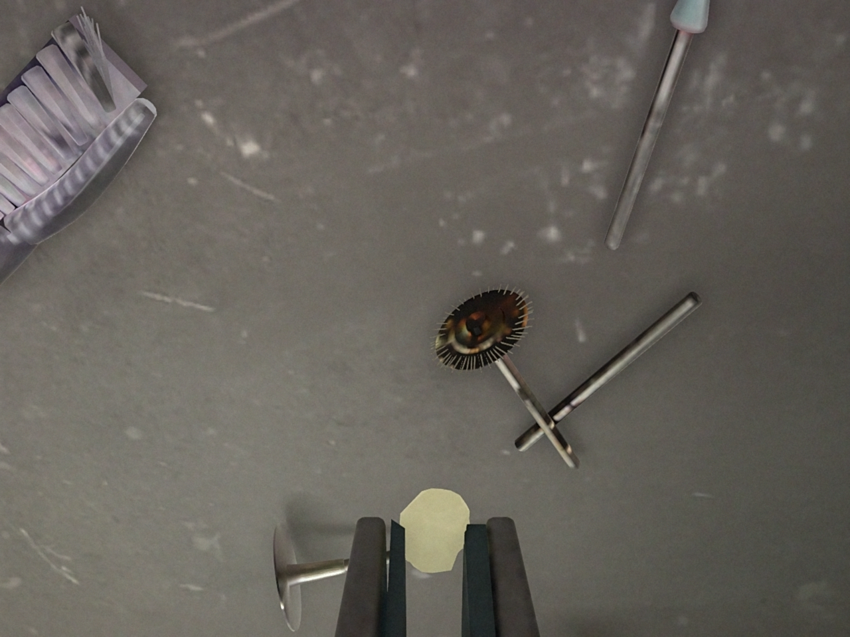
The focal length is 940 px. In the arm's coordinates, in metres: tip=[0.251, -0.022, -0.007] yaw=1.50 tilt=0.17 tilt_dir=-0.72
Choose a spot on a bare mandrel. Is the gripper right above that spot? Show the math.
Bare mandrel: at (677, 316)
Where the gripper would land: (459, 377)
Offset right in the image ~ 0.036 m
Offset up in the image ~ 0.020 m
Image right, in the arm's axes = (cos(yaw), sin(yaw)) = (cos(1.50), sin(1.50)) = (0.071, 0.997)
Image up, in the arm's axes = (-sin(yaw), cos(yaw)) = (-0.997, 0.071)
Move = offset right * image right + offset up * image up = 0.036 * (0.071, 0.997) + 0.020 * (-0.997, 0.071) = (-0.017, 0.037) m
New position = tip + move = (0.251, -0.022) + (-0.017, 0.037) = (0.234, 0.015) m
Distance to move = sqrt((-0.017)**2 + 0.037**2) = 0.041 m
Lined up (within 0.02 m)? 0.041 >= 0.02, so no
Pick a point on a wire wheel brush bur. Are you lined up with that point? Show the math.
Wire wheel brush bur: at (475, 336)
Where the gripper would land: (459, 377)
Offset right in the image ~ 0.003 m
Offset up in the image ~ 0.019 m
Image right, in the arm's axes = (cos(yaw), sin(yaw)) = (cos(1.50), sin(1.50)) = (0.071, 0.997)
Image up, in the arm's axes = (-sin(yaw), cos(yaw)) = (-0.997, 0.071)
Move = offset right * image right + offset up * image up = 0.003 * (0.071, 0.997) + 0.019 * (-0.997, 0.071) = (-0.019, 0.004) m
New position = tip + move = (0.251, -0.022) + (-0.019, 0.004) = (0.232, -0.018) m
Distance to move = sqrt((-0.019)**2 + 0.004**2) = 0.019 m
Lined up (within 0.02 m)? 0.019 < 0.02, so yes
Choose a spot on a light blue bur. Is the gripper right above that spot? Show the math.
Light blue bur: at (689, 22)
Where the gripper would land: (459, 377)
Offset right in the image ~ 0.029 m
Offset up in the image ~ 0.069 m
Image right, in the arm's axes = (cos(yaw), sin(yaw)) = (cos(1.50), sin(1.50)) = (0.071, 0.997)
Image up, in the arm's axes = (-sin(yaw), cos(yaw)) = (-0.997, 0.071)
Move = offset right * image right + offset up * image up = 0.029 * (0.071, 0.997) + 0.069 * (-0.997, 0.071) = (-0.067, 0.034) m
New position = tip + move = (0.251, -0.022) + (-0.067, 0.034) = (0.184, 0.012) m
Distance to move = sqrt((-0.067)**2 + 0.034**2) = 0.075 m
Lined up (within 0.02 m)? 0.075 >= 0.02, so no
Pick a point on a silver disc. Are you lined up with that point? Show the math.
Silver disc: at (289, 594)
Where the gripper would land: (459, 377)
Offset right in the image ~ -0.033 m
Offset up in the image ~ -0.045 m
Image right, in the arm's axes = (cos(yaw), sin(yaw)) = (cos(1.50), sin(1.50)) = (0.071, 0.997)
Image up, in the arm's axes = (-sin(yaw), cos(yaw)) = (-0.997, 0.071)
Move = offset right * image right + offset up * image up = -0.033 * (0.071, 0.997) + (-0.045) * (-0.997, 0.071) = (0.043, -0.036) m
New position = tip + move = (0.251, -0.022) + (0.043, -0.036) = (0.294, -0.058) m
Distance to move = sqrt(0.043**2 + (-0.036)**2) = 0.056 m
Lined up (within 0.02 m)? 0.056 >= 0.02, so no
